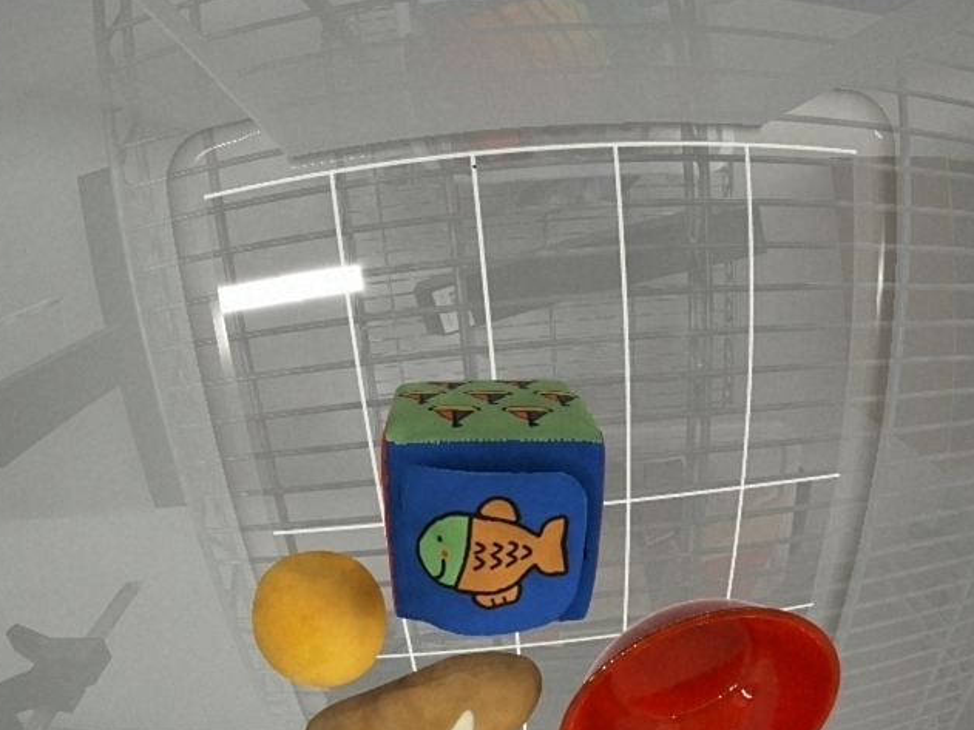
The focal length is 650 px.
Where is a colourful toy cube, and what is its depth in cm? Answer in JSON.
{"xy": [520, 460], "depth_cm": 21.6}
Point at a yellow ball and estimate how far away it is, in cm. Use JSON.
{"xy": [341, 602], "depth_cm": 27.7}
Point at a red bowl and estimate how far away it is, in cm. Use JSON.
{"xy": [642, 719], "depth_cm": 36.8}
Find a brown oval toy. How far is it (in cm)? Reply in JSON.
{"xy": [423, 729], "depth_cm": 30.8}
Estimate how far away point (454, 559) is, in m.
0.220
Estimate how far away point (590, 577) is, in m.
0.236
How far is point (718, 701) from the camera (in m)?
0.365
